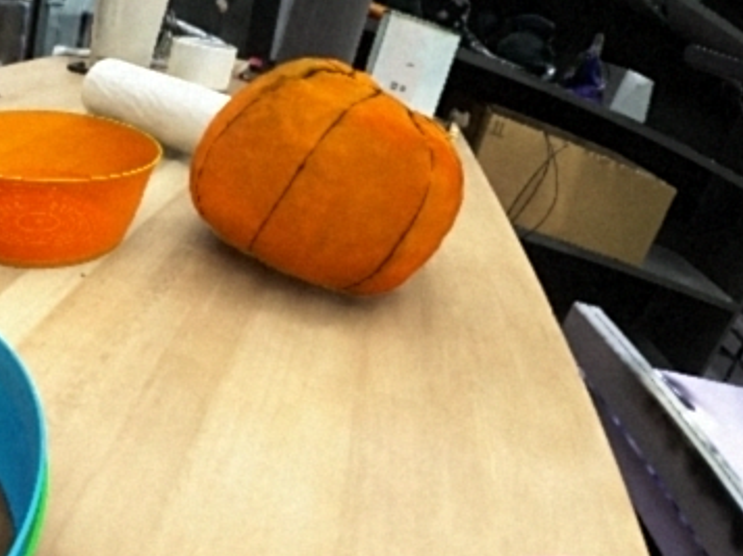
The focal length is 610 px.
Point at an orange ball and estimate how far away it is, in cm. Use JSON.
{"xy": [267, 192], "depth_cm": 25.9}
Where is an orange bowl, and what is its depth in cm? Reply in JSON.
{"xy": [11, 213], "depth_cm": 22.7}
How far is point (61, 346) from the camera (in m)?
0.217
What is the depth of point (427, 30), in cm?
79.5
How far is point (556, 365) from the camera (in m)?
0.321
